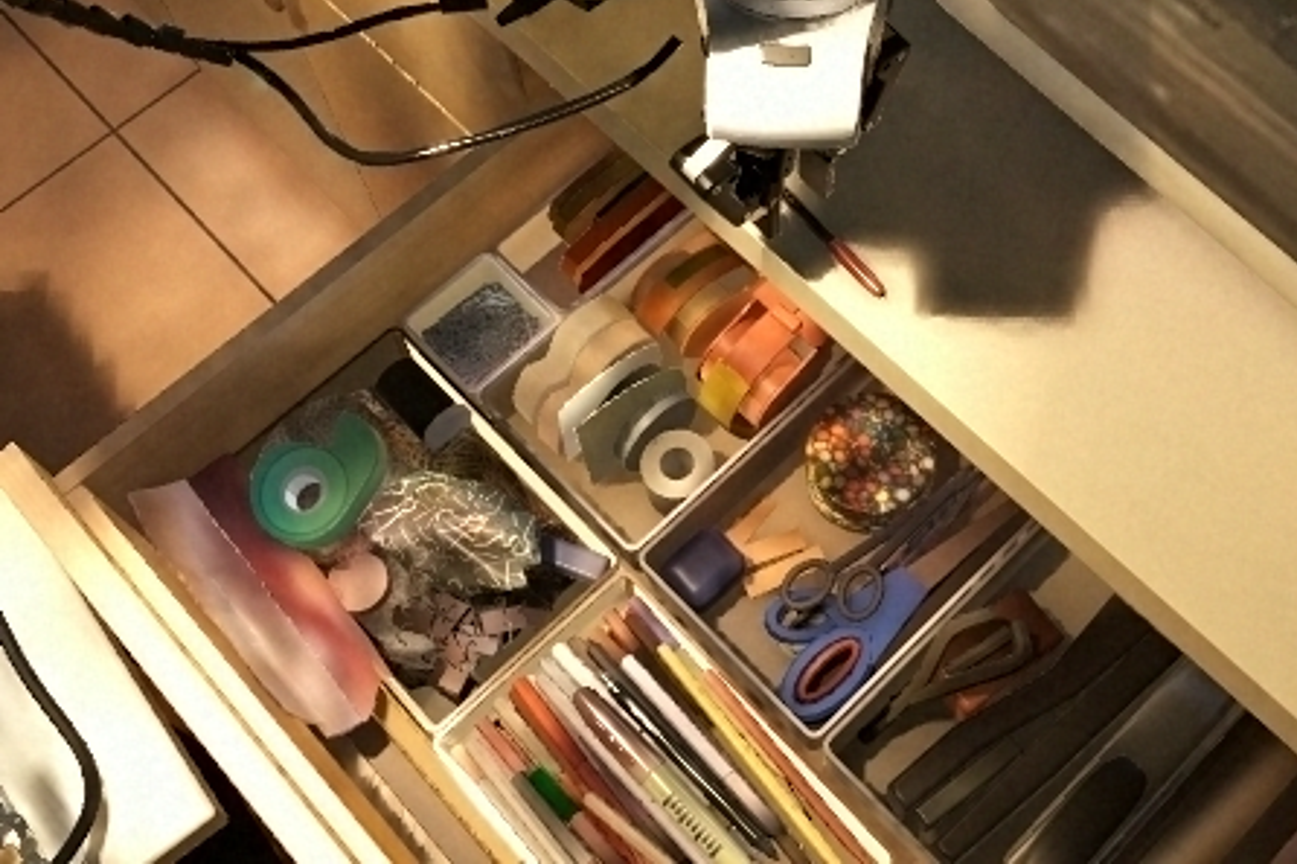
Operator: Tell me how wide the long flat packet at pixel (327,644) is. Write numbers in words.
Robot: Sixty-seven millimetres.
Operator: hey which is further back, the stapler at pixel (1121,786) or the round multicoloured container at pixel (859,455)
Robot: The round multicoloured container.
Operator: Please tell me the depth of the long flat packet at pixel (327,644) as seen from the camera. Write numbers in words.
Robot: Nine hundred twenty-four millimetres.
